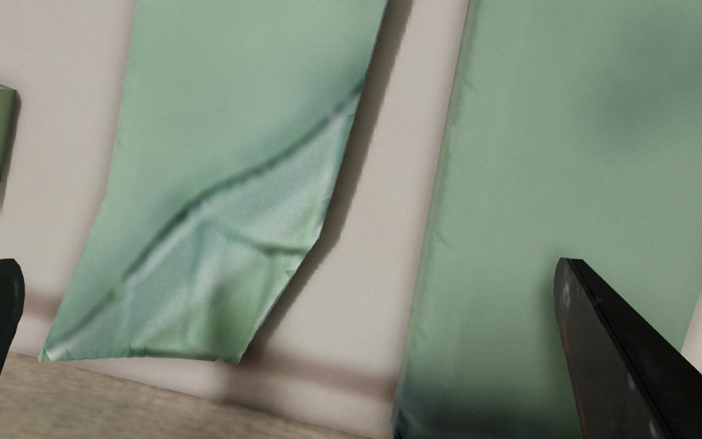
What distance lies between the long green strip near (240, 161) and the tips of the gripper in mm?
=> Approx. 62 millimetres.
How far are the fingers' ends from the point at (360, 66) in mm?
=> Approx. 63 millimetres.
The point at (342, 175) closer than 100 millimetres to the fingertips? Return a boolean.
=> True
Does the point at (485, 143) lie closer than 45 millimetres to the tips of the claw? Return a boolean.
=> False
